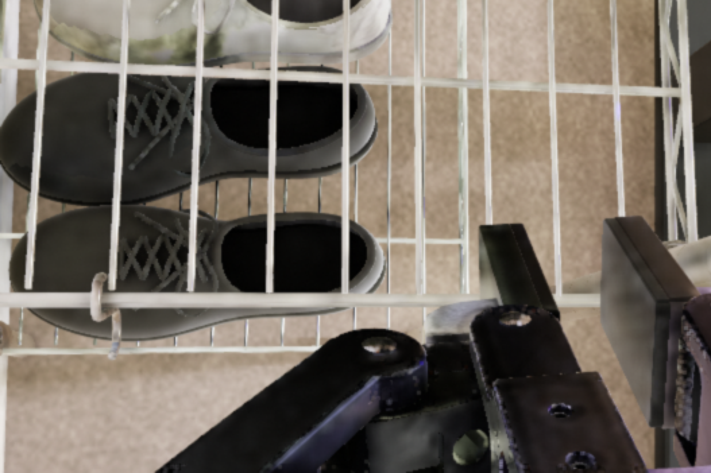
<question>In this picture, the hook is left of the gripper or right? Reply in plain English.</question>
<answer>Relative to the gripper, the hook is on the left.</answer>
<question>Suppose you drive the end effector forward by 11 centimeters. Would you still come up short of the spot at (3, 59)?</question>
<answer>yes</answer>
<question>What lateral offset do the fingertips have to make up to be aligned with the spot at (3, 59)? Reply in plain English.</question>
<answer>With respect to the gripper tips, the lateral displacement of the spot at (3, 59) is 17.8 centimeters to the left.</answer>
